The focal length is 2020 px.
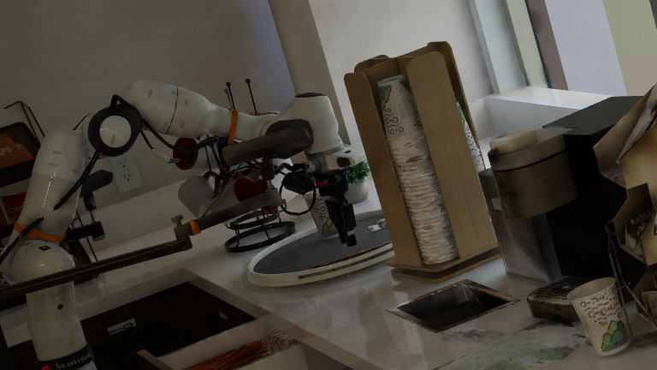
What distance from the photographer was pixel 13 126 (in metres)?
5.47

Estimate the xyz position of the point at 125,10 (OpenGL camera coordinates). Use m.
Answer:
(-0.563, 0.482, -5.603)

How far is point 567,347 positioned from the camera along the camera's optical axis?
140.16 inches

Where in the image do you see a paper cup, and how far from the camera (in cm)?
[600,313], 343.2 cm

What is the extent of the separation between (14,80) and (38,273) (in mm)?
1399

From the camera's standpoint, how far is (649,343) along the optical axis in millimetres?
3450

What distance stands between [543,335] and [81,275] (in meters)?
0.92

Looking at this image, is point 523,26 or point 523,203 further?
point 523,26

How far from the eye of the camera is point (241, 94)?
5738mm

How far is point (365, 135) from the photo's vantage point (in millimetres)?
4285

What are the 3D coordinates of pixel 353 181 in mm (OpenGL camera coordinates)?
(65, 10, -5222)

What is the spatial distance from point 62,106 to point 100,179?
0.71 m

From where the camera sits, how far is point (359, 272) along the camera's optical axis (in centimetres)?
452.6

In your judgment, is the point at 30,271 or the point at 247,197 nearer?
the point at 30,271

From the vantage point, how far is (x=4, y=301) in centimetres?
517.5

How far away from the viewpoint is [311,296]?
444.1 cm

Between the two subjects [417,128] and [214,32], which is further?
[214,32]

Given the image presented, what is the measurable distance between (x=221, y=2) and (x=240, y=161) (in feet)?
5.75
